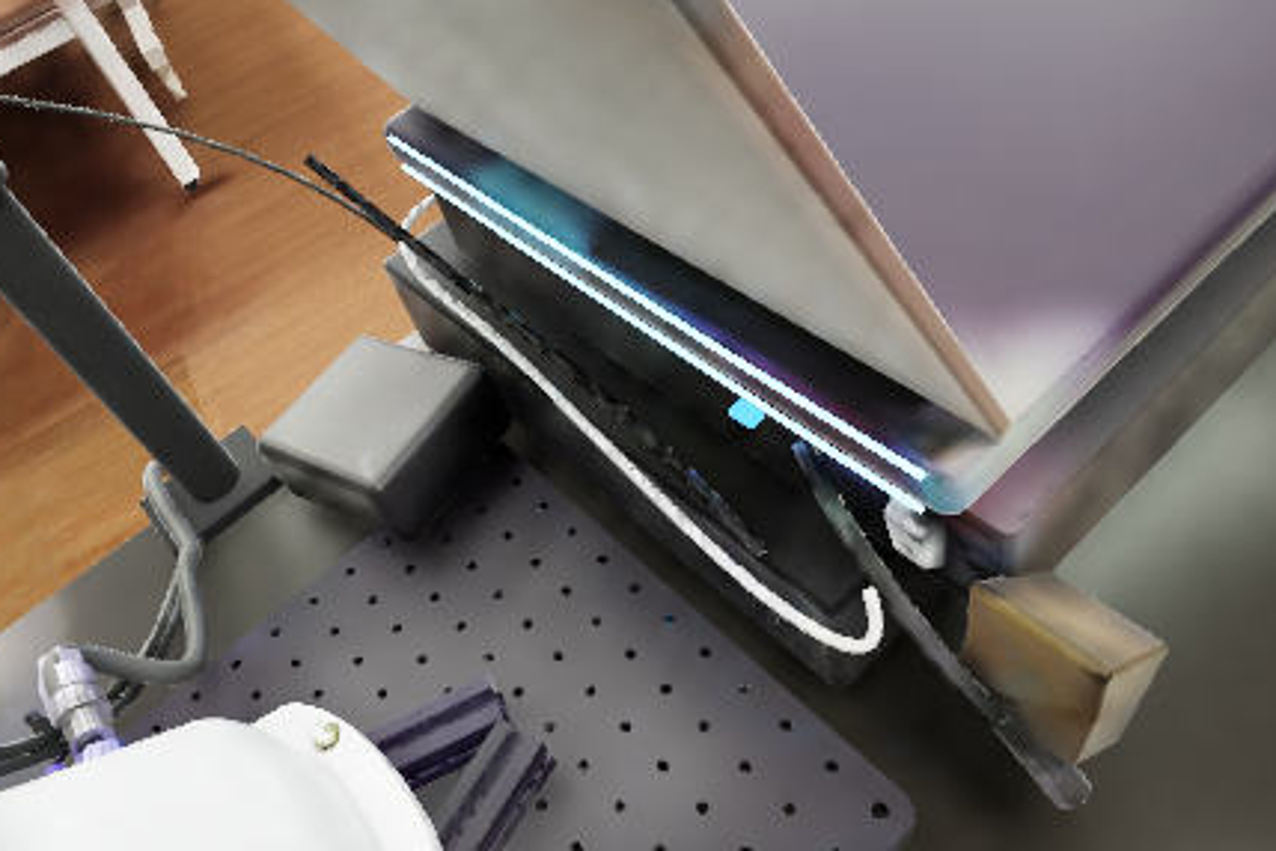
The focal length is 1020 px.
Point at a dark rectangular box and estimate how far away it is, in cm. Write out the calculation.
Pixel: (394, 456)
Opposite edges: (324, 506), (448, 357)
Size in pixels = sqrt((448 - 324)^2 + (506 - 357)^2) = 194 px
Actual size ≈ 11.1 cm
Depth = focal length * actual size / size in pixels = 1020 * 11.1 / 194 = 58.4 cm
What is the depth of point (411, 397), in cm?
56.5
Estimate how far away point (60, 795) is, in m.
0.35
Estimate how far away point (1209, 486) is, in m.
0.47
